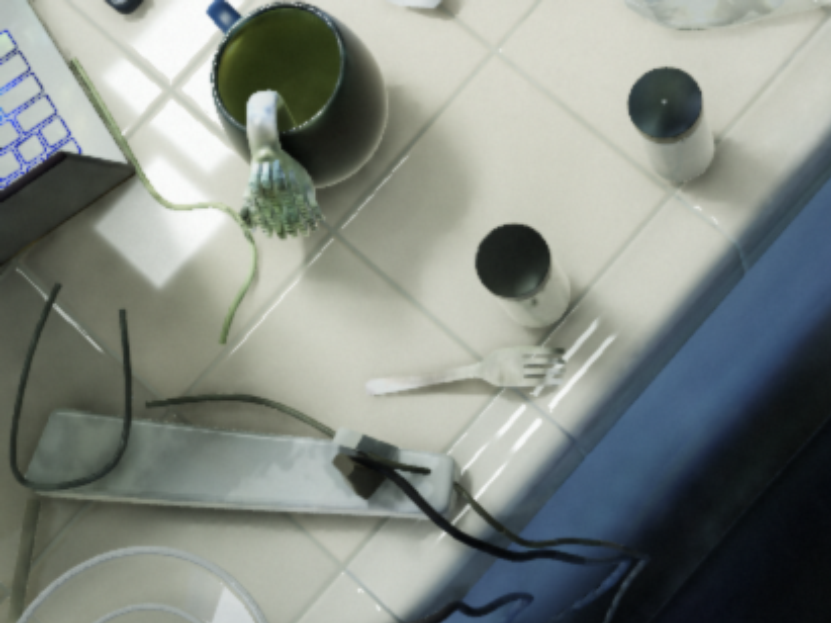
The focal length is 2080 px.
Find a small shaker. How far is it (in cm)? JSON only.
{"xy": [686, 154], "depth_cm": 125.0}
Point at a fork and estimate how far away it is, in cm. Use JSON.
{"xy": [492, 371], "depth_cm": 127.3}
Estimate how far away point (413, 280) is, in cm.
131.4
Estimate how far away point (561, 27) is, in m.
1.34
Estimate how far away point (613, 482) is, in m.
1.48
